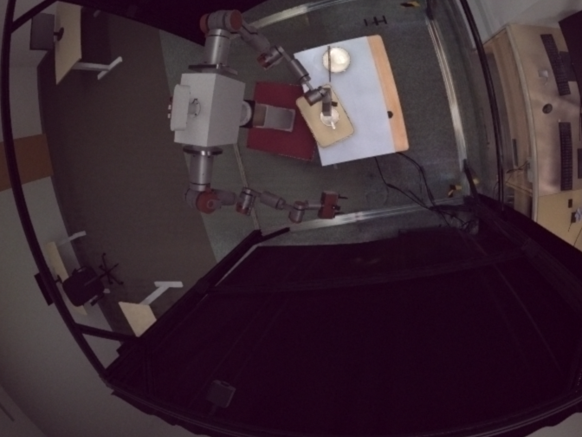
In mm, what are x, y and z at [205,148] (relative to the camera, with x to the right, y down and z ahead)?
(-350, -287, 1013)

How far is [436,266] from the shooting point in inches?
47.80

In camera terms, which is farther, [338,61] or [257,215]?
[257,215]

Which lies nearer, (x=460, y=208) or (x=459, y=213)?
(x=460, y=208)

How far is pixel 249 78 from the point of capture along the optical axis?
2.237 m

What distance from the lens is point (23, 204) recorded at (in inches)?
25.05

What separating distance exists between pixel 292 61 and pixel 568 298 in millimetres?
1717

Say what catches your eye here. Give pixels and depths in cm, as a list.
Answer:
- cream plate [339, 65]: 147.8 cm

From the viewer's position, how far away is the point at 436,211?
6.994ft

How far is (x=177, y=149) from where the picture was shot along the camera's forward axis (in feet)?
8.795

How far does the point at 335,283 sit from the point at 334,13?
2.244 meters

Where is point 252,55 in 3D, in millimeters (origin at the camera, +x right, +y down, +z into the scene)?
(-360, -1552, 2155)

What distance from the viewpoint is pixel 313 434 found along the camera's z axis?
0.553 metres

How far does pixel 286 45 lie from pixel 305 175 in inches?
49.40

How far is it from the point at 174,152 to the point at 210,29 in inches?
82.92

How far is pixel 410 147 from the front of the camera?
6.805 ft

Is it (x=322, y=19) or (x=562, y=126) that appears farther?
(x=322, y=19)

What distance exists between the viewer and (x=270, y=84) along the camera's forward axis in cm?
191.6
